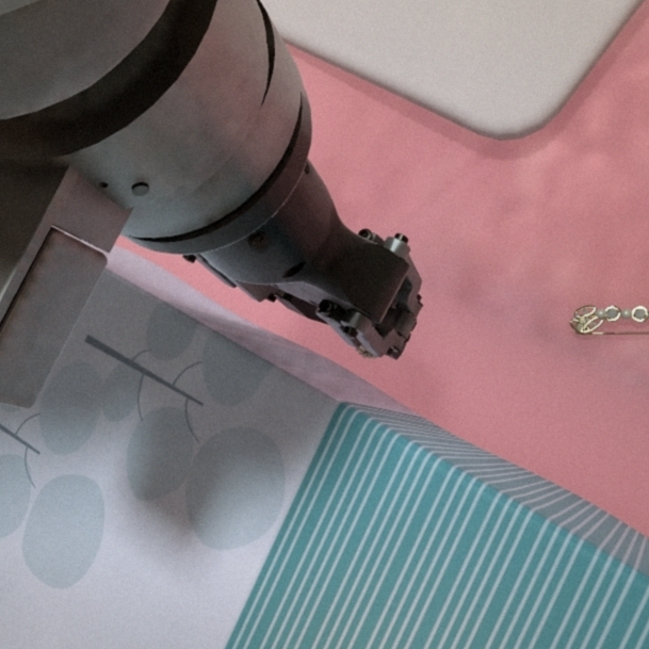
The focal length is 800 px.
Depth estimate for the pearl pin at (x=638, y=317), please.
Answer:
36.5 centimetres
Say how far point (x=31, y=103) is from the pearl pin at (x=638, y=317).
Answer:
30.0 centimetres
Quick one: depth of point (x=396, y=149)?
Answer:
43.2 centimetres
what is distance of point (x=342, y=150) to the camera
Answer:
44.4 centimetres
